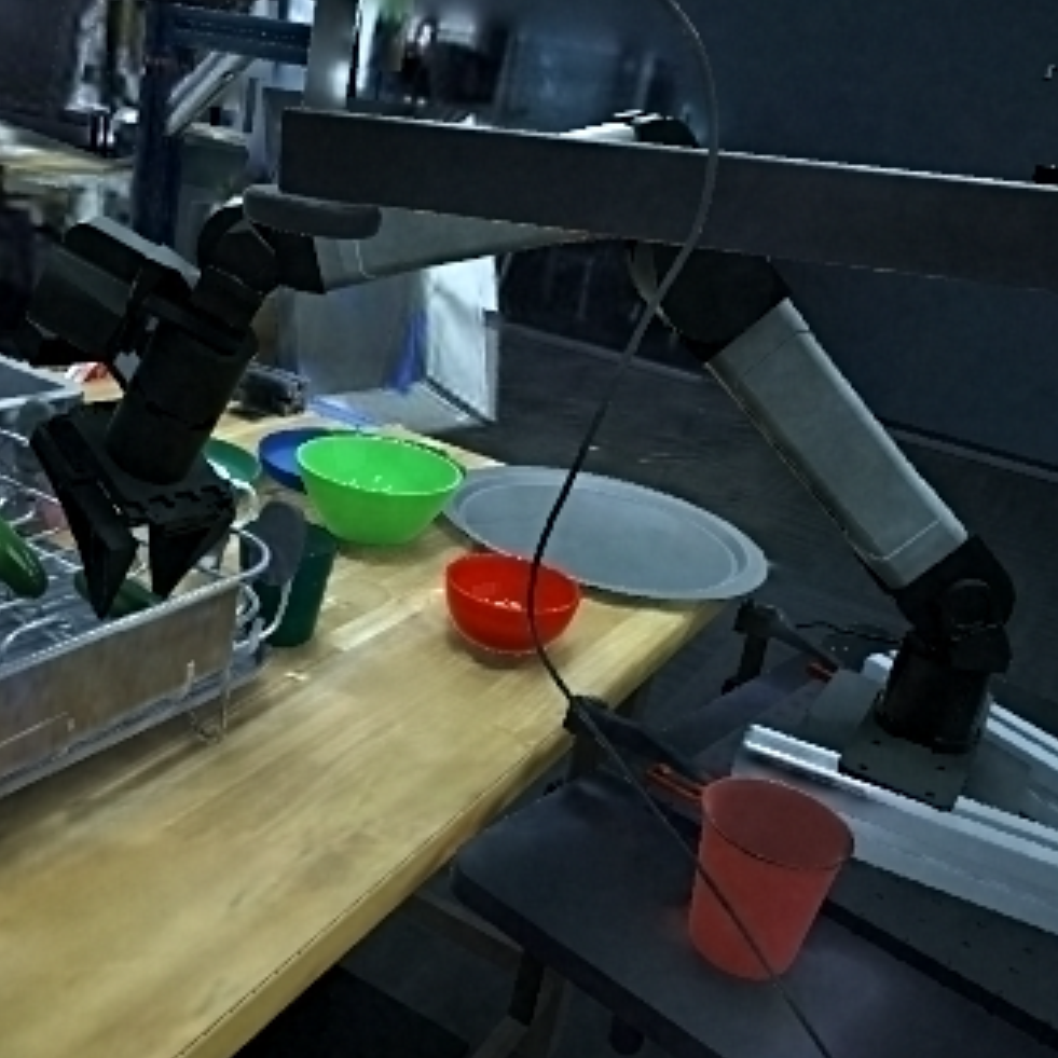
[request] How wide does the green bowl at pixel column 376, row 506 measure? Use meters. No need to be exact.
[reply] approx. 0.13 m
